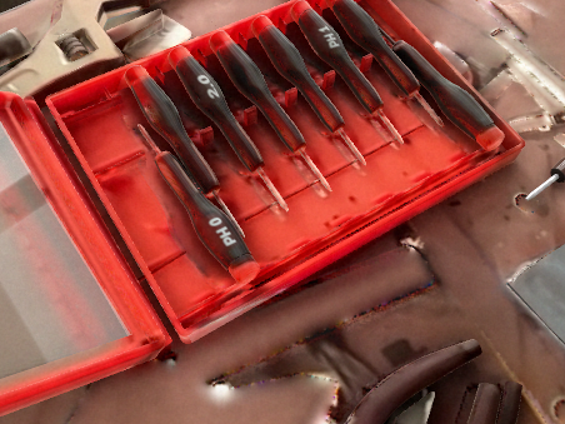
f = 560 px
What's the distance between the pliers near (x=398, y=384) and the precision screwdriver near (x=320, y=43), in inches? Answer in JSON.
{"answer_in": 6.8}
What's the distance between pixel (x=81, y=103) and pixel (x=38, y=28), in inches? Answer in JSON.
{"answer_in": 2.4}
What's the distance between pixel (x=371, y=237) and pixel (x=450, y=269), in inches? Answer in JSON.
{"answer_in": 1.5}
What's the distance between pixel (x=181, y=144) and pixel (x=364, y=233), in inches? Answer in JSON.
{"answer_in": 3.6}
